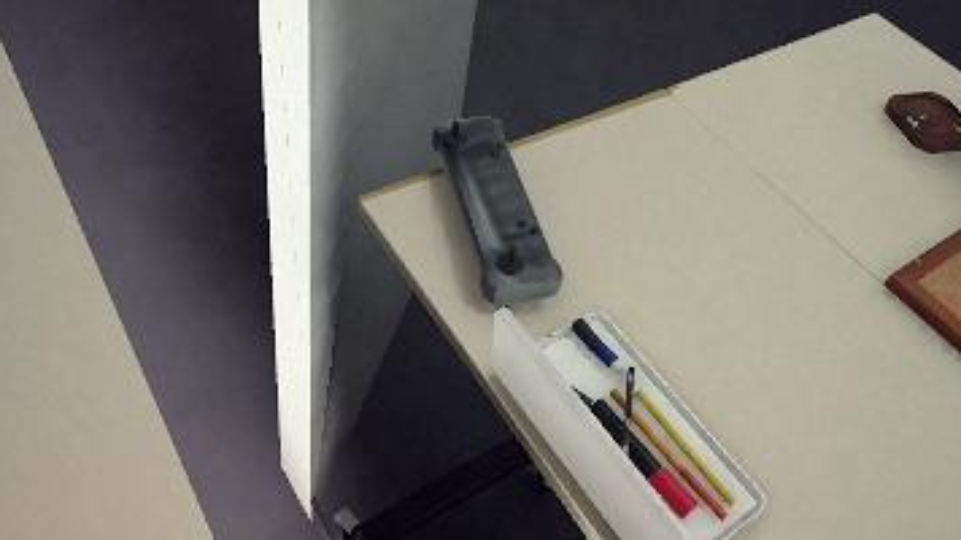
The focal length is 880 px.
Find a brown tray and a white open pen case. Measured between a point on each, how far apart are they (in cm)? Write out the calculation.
Brown tray: at (940, 141), depth ≈ 100.7 cm
White open pen case: at (597, 465), depth ≈ 58.6 cm
Difference in the image plane ≈ 48.6 cm
Depth difference = 100.7 − 58.6 = 42.1 cm
Straight-line distance = √(difference in the image plane² + depth difference²) = √(48.6² + 42.1²) = 64.3 cm
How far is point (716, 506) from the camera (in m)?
0.638
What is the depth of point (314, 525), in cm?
134.9
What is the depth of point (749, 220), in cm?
88.4
